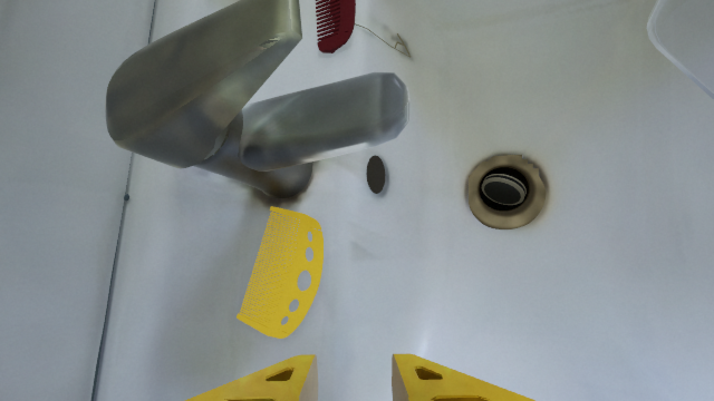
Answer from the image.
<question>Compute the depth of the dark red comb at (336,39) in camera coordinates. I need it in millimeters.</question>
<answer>259 mm</answer>
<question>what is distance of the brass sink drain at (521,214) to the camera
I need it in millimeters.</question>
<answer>307 mm</answer>
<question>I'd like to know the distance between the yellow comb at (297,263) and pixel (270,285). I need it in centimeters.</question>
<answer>2.7 cm</answer>
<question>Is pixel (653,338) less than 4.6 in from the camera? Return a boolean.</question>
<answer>false</answer>
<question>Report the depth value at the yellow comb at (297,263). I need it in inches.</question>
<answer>9.5 in</answer>
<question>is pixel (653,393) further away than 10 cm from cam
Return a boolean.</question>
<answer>true</answer>
